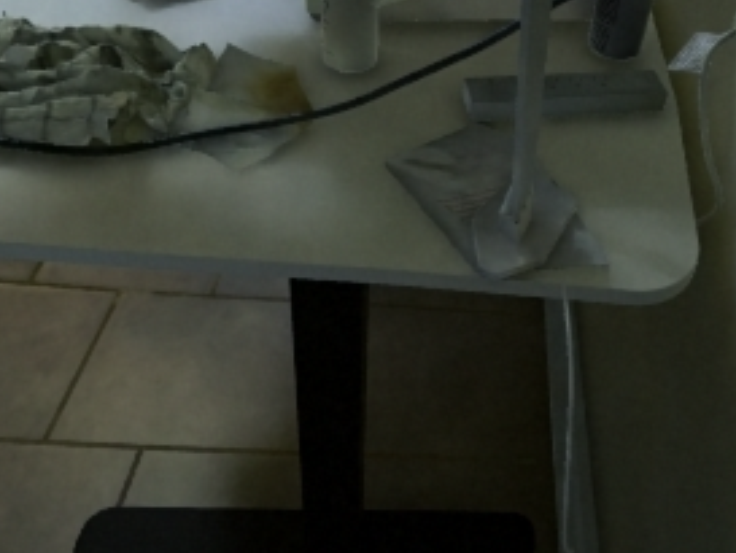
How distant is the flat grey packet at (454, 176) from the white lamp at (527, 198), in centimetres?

10 centimetres

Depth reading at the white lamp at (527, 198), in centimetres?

70 centimetres

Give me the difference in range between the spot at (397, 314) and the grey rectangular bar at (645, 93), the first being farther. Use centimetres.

81 centimetres

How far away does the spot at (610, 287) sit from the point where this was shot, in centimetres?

69 centimetres

